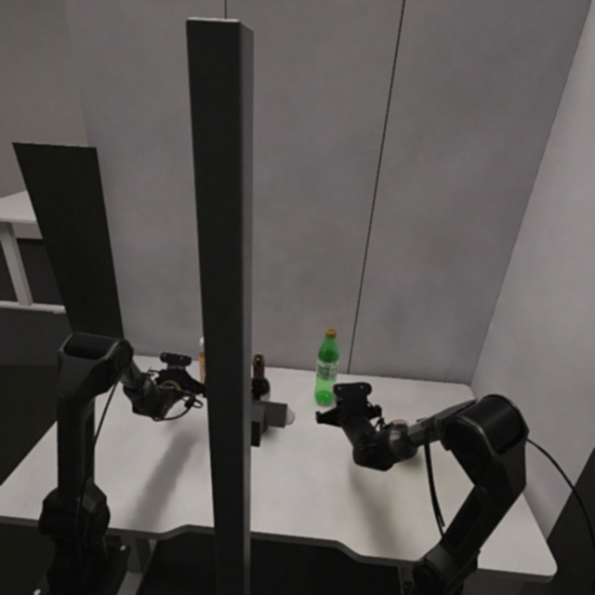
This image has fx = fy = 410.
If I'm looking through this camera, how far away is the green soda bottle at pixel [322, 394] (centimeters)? 118.3cm
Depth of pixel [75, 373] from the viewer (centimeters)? 63.3cm
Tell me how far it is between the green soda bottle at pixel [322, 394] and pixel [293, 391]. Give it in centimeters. 11.3cm
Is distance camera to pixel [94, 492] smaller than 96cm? yep
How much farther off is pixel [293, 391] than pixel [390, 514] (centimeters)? 35.7cm
